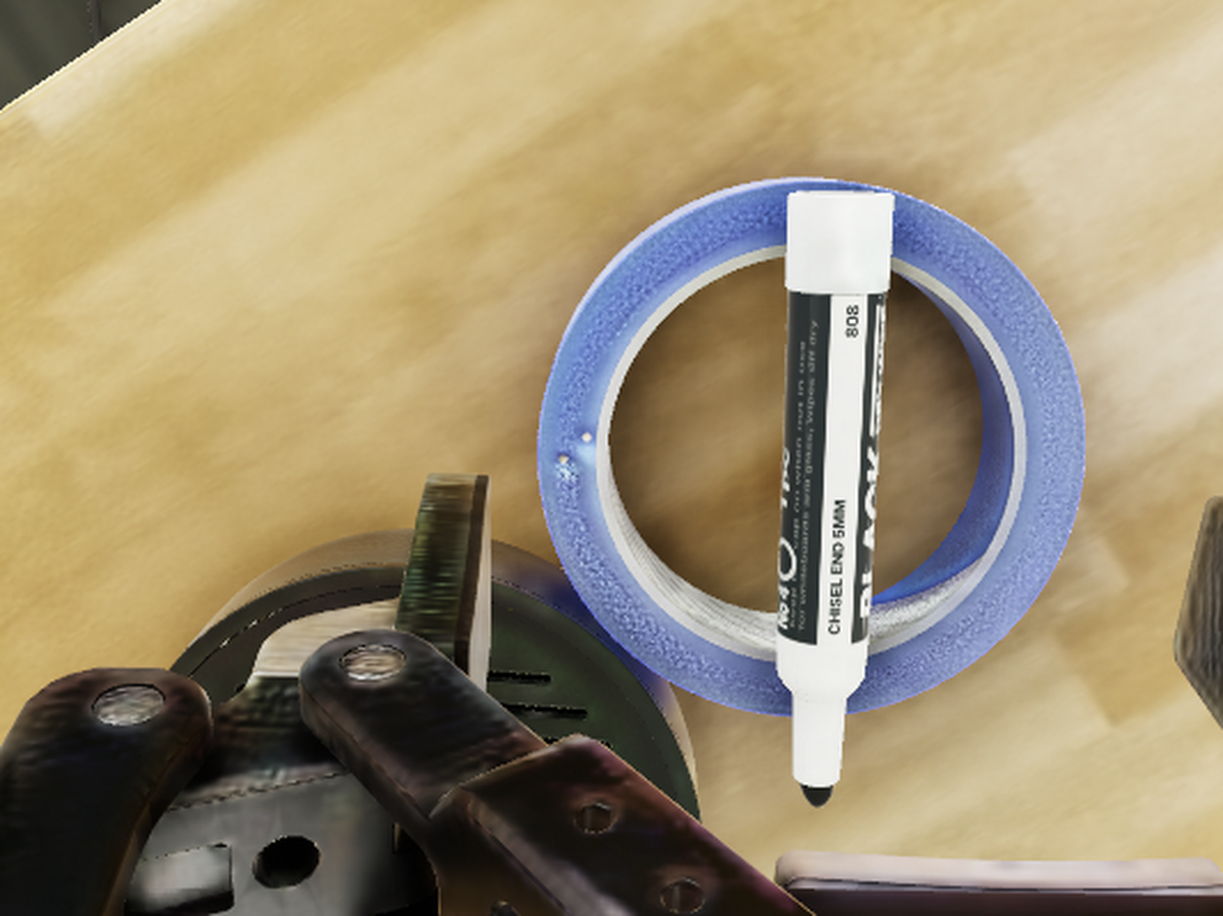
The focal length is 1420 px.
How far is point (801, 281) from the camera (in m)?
0.248
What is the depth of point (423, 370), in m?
0.294
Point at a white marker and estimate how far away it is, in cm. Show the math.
Pixel: (840, 366)
Edge pixels: (823, 803), (840, 193)
Apparent size = √((840 − 823)² + (803 − 193)²) = 610 px
Actual size ≈ 11.4 cm
Distance = focal length × actual size ÷ apparent size = 1420 × 11.4 ÷ 610 = 26.5 cm
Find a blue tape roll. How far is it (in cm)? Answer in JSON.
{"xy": [586, 524], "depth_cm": 27.3}
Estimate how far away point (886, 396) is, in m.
0.291
